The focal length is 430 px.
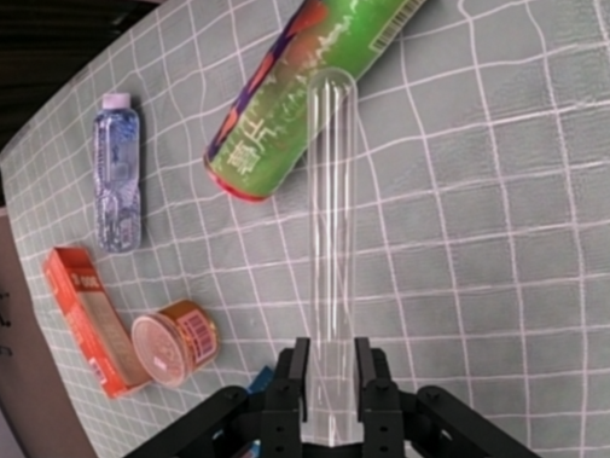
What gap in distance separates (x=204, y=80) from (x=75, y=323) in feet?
1.311

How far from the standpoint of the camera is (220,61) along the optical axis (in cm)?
36.7

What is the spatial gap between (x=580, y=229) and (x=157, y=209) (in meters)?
0.407

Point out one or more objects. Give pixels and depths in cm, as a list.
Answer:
- blue transparent bottle (116, 193): 42.5 cm
- green cylindrical can (365, 5): 23.2 cm
- clear round jar (202, 325): 43.1 cm
- long clear cylinder (333, 145): 15.4 cm
- orange box (122, 361): 52.7 cm

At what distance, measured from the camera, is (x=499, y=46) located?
0.815ft

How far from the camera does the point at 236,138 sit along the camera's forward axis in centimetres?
29.5

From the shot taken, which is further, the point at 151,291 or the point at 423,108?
the point at 151,291

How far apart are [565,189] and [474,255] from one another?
0.082 meters

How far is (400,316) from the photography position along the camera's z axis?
0.333m

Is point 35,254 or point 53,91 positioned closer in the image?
point 35,254

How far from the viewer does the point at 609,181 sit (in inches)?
9.03

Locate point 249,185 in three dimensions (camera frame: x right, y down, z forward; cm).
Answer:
(-4.1, -3.2, 31.0)

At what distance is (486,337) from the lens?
0.299 meters

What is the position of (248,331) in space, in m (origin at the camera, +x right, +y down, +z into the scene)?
(-0.058, 0.104, 0.425)

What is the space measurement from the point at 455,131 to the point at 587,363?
7.82 inches

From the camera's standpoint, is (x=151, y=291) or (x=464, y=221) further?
(x=151, y=291)

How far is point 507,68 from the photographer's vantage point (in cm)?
25.0

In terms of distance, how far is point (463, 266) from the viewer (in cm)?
29.7
